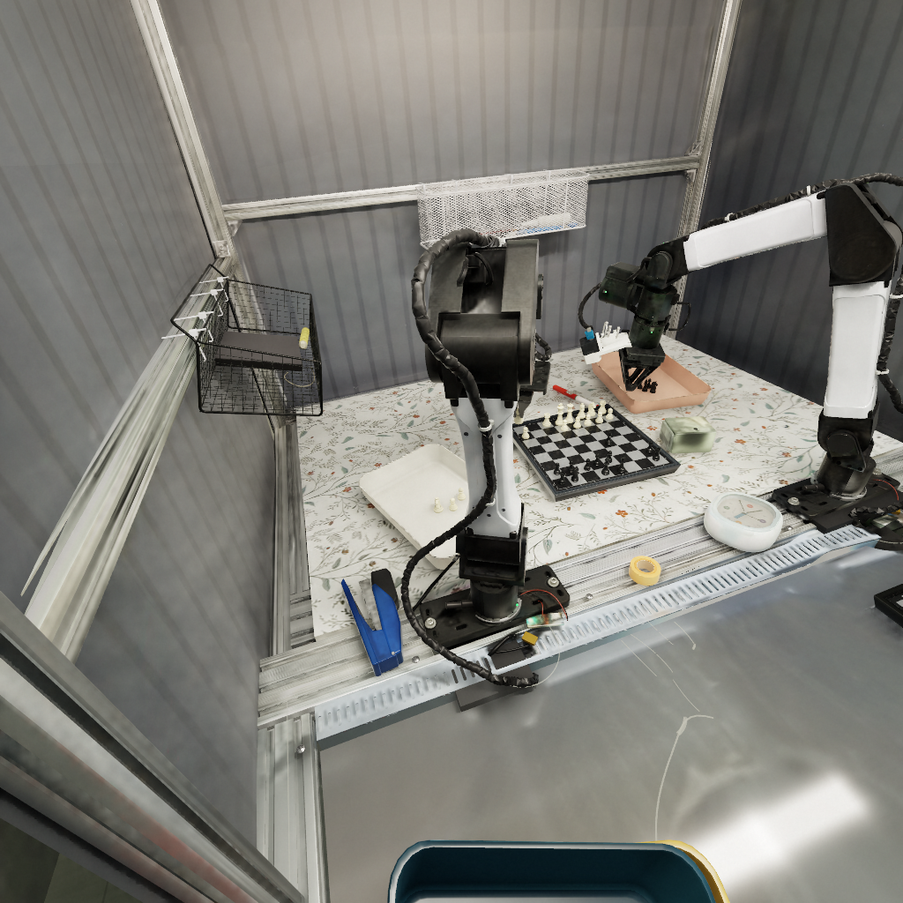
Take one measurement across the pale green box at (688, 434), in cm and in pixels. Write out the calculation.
Actual size ≈ 7.4 cm
Edge pixels: (688, 417), (688, 453)
Size in pixels = 453 - 417 = 36 px
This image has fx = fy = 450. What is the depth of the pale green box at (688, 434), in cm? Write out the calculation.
Depth = focal length * actual size / size in pixels = 450 * 7.4 / 36 = 92.5 cm
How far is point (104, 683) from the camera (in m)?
0.27
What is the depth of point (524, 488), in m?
0.84
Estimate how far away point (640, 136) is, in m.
1.12
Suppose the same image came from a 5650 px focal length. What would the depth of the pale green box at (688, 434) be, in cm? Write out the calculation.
Depth = focal length * actual size / size in pixels = 5650 * 7.4 / 36 = 1161.4 cm
